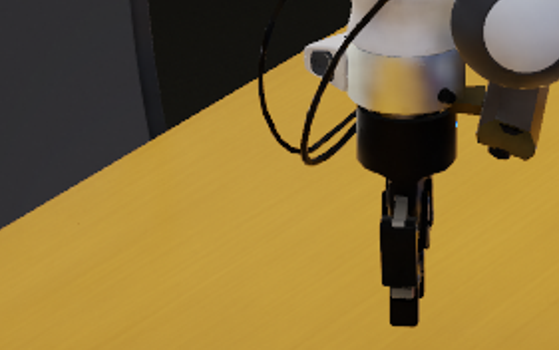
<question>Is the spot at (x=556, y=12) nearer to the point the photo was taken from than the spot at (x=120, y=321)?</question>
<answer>Yep.</answer>
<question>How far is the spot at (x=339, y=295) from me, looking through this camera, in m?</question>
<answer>3.88</answer>
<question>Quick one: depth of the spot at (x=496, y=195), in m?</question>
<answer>4.08</answer>
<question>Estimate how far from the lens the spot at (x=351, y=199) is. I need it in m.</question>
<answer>4.08</answer>
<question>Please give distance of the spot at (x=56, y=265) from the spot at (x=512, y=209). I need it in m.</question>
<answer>0.40</answer>
